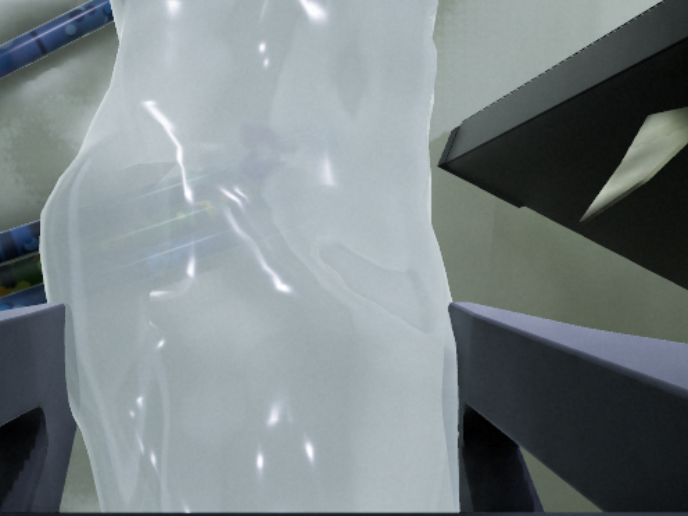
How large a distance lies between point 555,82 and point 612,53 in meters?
0.026

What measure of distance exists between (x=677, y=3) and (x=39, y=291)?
170mm

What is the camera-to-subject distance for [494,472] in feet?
0.332

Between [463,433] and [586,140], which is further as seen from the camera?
[586,140]

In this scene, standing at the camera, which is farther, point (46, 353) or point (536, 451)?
point (46, 353)

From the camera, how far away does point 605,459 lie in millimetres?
61

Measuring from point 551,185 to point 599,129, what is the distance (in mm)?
45

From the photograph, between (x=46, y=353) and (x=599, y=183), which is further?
(x=599, y=183)

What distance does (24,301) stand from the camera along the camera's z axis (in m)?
0.253

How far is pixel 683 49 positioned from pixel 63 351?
136 millimetres

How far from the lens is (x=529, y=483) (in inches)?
3.95

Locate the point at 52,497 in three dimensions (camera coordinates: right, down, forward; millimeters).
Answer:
(-32, 26, 104)

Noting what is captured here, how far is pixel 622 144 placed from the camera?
0.777ft

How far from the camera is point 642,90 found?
209mm

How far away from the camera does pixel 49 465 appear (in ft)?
0.336

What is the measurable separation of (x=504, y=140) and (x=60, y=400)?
0.583ft

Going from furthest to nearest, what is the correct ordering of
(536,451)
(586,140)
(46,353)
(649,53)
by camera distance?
(586,140)
(649,53)
(46,353)
(536,451)

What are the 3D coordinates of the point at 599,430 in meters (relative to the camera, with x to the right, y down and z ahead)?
(0.016, 0.011, 0.062)

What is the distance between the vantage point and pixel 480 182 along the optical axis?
0.297 meters

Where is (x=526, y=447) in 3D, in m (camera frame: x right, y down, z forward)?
(0.015, 0.015, 0.079)

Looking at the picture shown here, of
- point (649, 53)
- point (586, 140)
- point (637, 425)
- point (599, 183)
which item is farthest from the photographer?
point (599, 183)

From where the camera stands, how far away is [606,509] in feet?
0.201

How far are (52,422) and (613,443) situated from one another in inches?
2.58
